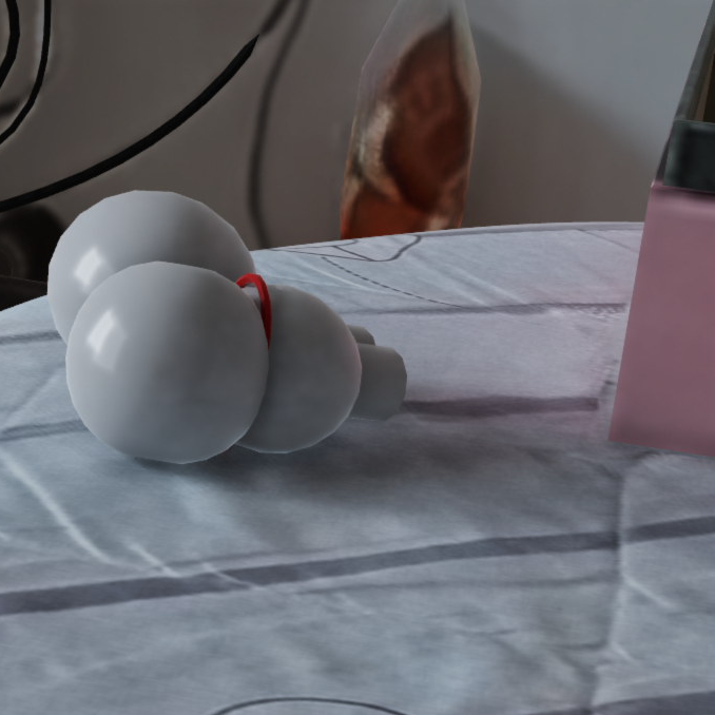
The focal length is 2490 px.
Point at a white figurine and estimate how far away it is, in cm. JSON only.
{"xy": [124, 275], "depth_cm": 42.8}
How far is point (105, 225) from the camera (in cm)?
46.3
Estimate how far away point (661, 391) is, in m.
0.466
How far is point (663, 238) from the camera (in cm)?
45.6
